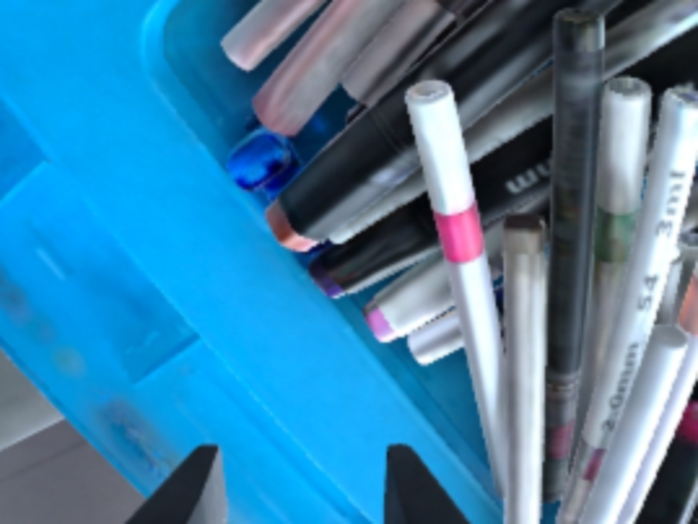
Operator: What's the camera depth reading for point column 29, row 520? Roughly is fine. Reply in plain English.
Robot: About 76 centimetres from the camera.
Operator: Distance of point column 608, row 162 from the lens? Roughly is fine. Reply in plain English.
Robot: 16 centimetres from the camera.
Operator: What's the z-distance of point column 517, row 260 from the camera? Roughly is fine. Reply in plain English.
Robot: Close to 18 centimetres.
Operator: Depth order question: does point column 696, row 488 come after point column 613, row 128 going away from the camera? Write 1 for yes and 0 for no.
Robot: 1
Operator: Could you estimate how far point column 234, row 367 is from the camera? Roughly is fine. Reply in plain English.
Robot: I'd estimate 21 centimetres.
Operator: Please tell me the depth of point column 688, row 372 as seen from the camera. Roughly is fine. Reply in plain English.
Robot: The depth is 18 centimetres.
